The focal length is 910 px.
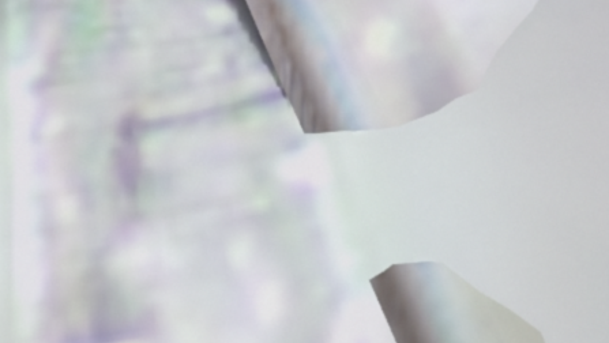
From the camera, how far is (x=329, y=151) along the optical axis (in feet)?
0.446

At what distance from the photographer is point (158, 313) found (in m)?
0.126

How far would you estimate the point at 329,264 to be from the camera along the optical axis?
12.7 cm

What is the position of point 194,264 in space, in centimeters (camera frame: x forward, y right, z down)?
(13.0, -1.6, 1.3)

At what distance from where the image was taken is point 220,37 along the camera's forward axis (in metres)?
0.157

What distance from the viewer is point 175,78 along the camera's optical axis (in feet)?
0.497

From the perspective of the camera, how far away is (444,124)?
0.133 m

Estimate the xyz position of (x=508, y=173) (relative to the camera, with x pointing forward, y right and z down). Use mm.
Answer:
(126, 27, 0)

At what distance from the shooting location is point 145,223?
134 millimetres

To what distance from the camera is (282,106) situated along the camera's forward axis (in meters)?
0.143

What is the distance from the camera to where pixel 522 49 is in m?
0.135
